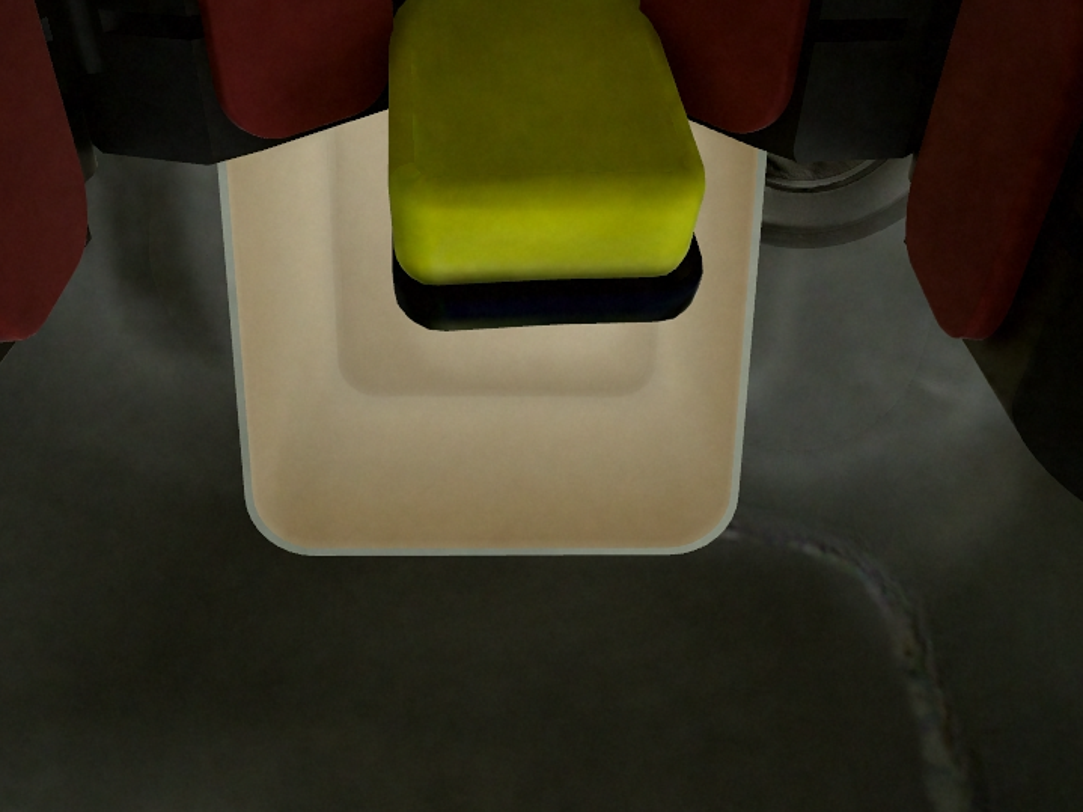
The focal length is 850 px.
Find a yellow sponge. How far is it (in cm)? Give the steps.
Position in the image: (550, 226)
Edge pixels: (388, 78), (672, 78)
Apparent size = 672 - 388 = 284 px
Actual size ≈ 4.0 cm
Depth = focal length · actual size / apparent size = 850 · 4.0 / 284 = 12.0 cm
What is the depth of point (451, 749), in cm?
21.9
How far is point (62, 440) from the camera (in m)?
0.28
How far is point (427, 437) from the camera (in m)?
0.27
